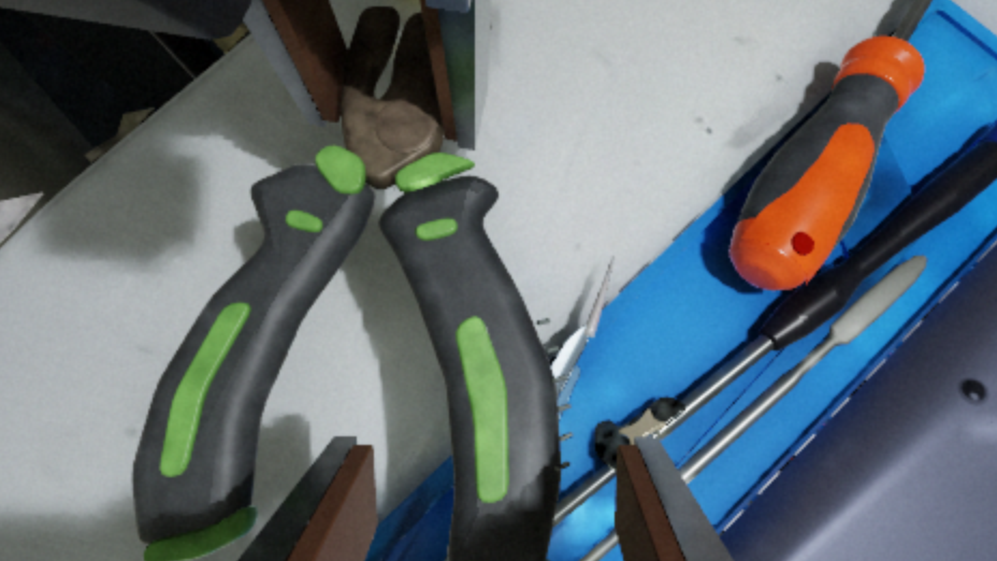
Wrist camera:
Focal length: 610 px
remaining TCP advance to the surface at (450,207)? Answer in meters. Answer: 0.032
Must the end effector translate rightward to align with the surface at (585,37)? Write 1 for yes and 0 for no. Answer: 1
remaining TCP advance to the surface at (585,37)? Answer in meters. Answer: 0.121
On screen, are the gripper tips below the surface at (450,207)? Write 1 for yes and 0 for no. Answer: 1
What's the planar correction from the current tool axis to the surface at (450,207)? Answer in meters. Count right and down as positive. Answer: (-0.010, -0.043)
